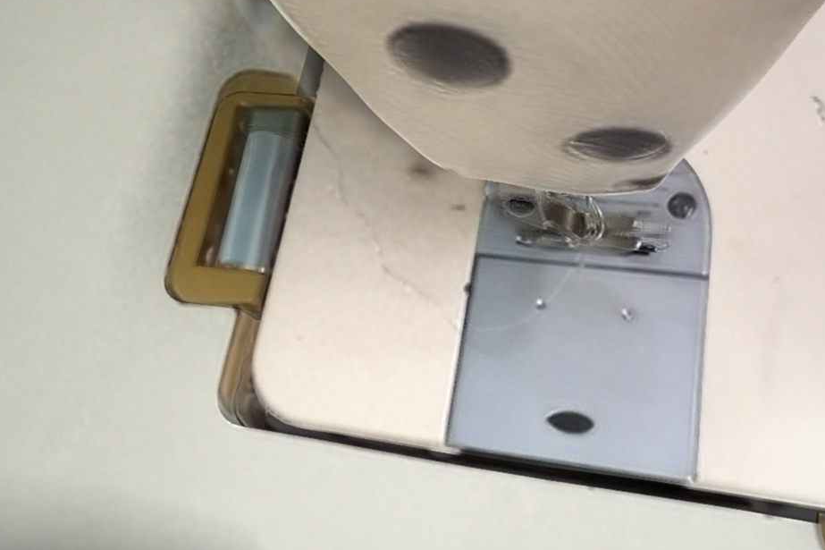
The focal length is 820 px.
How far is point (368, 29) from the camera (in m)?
0.11
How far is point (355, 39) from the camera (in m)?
0.11
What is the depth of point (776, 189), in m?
0.22
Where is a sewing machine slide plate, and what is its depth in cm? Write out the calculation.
Pixel: (537, 347)
Edges: (460, 344), (703, 381)
Apparent size = sqrt((703 - 460)**2 + (381 - 344)**2) = 246 px
True size ~ 6.4 cm
Depth = focal length * true size / apparent size = 820 * 6.4 / 246 = 21.3 cm
